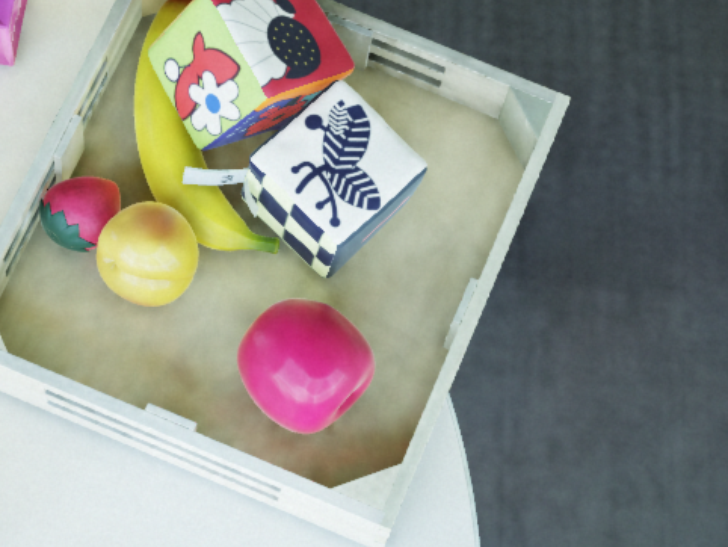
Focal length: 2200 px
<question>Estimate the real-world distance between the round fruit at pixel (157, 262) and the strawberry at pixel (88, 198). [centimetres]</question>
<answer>6 cm</answer>
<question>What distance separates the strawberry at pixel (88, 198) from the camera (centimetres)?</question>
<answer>132 cm</answer>
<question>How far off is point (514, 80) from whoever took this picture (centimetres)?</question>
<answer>137 cm</answer>
